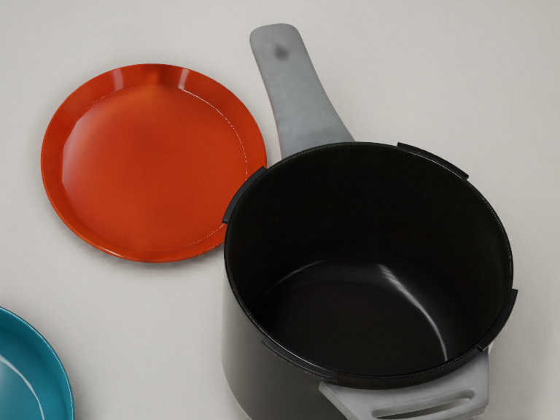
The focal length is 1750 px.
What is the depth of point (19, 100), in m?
0.792
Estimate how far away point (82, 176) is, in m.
0.775
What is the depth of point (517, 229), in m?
0.783
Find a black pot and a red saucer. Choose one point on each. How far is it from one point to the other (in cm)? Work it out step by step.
Black pot: pixel (329, 330), depth ≈ 74.4 cm
Red saucer: pixel (111, 163), depth ≈ 77.9 cm
Offset across the image ≈ 12.1 cm
Depth offset = 77.9 − 74.4 = 3.5 cm
Distance = √(offset across the image² + depth offset²) = √(12.1² + 3.5²) = 12.6 cm
